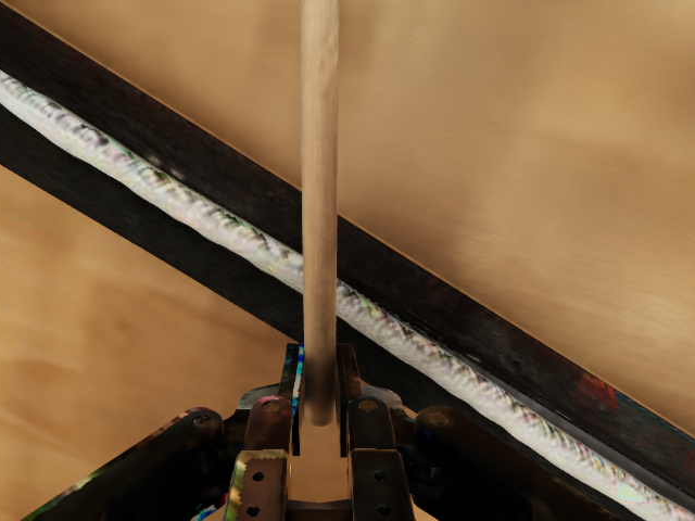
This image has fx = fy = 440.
The spot at pixel (x=506, y=14) or the white strip at (x=181, y=210): which one is nearer the camera?
=> The spot at pixel (x=506, y=14) and the white strip at (x=181, y=210) differ in depth, and the closer of them is the white strip at (x=181, y=210).
Which of these is closer to the viewer: the spot at pixel (x=332, y=416) or the spot at pixel (x=543, y=396)?
=> Out of the spot at pixel (x=332, y=416) and the spot at pixel (x=543, y=396), closest to the camera is the spot at pixel (x=332, y=416).
Tell me the distance from the camera to the spot at pixel (x=134, y=125). Report lengths in inches. A rough figure will do.
=> The distance from the camera to the spot at pixel (x=134, y=125) is 8 inches.
